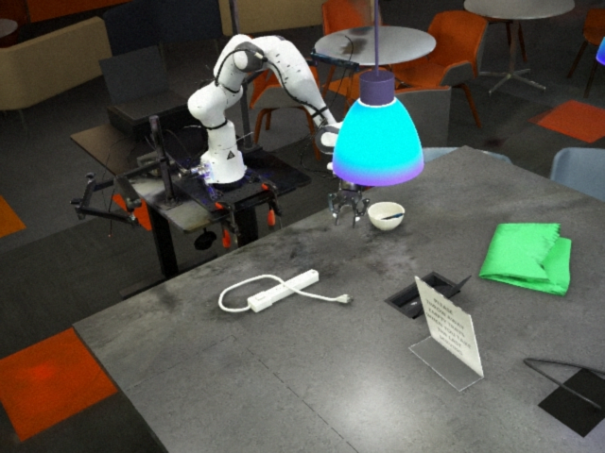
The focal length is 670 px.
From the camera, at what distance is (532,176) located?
268.2 centimetres

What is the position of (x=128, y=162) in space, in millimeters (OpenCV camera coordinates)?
(-769, -281, 2944)

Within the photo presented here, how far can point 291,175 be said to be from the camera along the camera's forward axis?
278.6cm

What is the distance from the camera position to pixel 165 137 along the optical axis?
3.195 meters

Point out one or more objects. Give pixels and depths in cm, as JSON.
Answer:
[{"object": "black cable", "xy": [565, 363], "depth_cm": 179.5}, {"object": "paper sign", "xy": [454, 334], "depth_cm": 177.3}, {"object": "green folded cloth", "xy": [511, 248], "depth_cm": 222.0}, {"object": "white bowl", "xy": [375, 217], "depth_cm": 246.6}]

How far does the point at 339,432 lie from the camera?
5.439 feet

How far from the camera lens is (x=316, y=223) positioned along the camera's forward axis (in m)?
2.495

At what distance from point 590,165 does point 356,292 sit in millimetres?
1497

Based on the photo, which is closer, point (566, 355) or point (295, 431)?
point (295, 431)

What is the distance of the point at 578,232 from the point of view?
2.328 m

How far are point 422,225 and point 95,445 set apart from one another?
171.6 cm

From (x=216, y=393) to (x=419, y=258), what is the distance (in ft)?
2.790

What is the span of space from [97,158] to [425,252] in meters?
1.609

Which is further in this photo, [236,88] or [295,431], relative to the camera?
[236,88]

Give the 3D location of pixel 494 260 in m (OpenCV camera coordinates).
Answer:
(0.630, 0.110, 2.189)

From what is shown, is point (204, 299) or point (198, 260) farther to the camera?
point (198, 260)

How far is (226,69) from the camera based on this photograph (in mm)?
2365

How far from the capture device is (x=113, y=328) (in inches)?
80.88
